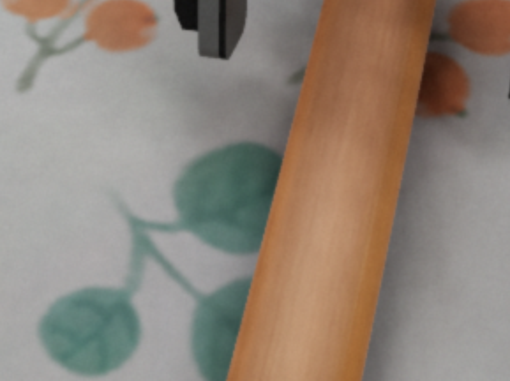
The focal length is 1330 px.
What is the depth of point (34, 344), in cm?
29.4
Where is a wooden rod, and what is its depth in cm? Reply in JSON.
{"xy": [297, 300], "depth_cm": 26.6}
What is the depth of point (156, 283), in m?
0.301
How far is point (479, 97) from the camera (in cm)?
32.5
